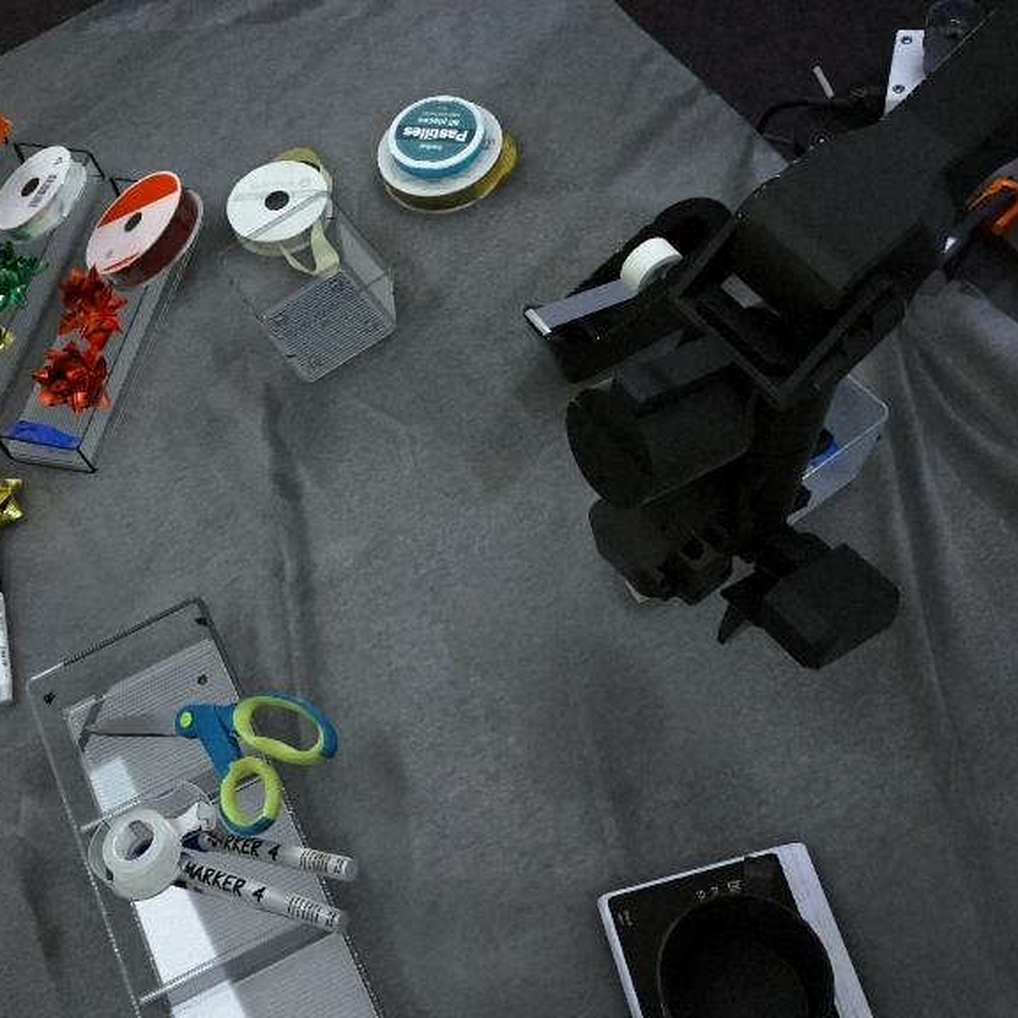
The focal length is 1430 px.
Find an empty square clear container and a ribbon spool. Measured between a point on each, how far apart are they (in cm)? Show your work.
Empty square clear container: pixel (297, 264), depth ≈ 108.8 cm
Ribbon spool: pixel (158, 207), depth ≈ 110.2 cm
Gap across the image ≈ 11.8 cm
Depth gap = 110.2 - 108.8 = 1.4 cm
Straight-line distance = sqrt(gap across the image^2 + depth gap^2) = sqrt(11.8^2 + 1.4^2) = 11.9 cm
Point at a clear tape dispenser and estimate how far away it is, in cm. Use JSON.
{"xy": [129, 866], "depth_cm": 84.3}
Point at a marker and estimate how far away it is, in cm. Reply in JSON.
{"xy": [244, 884], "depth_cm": 83.3}
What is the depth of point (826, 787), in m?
0.846
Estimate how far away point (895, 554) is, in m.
0.899
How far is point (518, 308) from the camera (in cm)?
106.2
